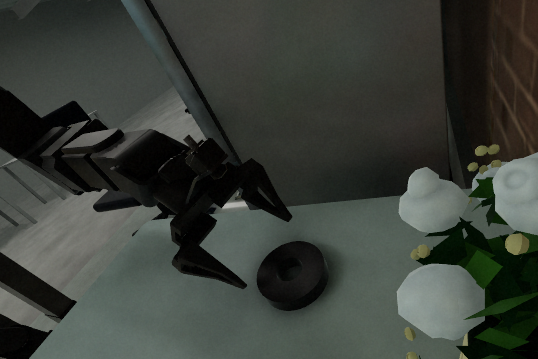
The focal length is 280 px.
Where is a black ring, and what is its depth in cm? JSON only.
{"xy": [309, 279], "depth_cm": 28.9}
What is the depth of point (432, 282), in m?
0.104
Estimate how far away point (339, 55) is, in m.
0.542
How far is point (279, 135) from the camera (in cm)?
70.1
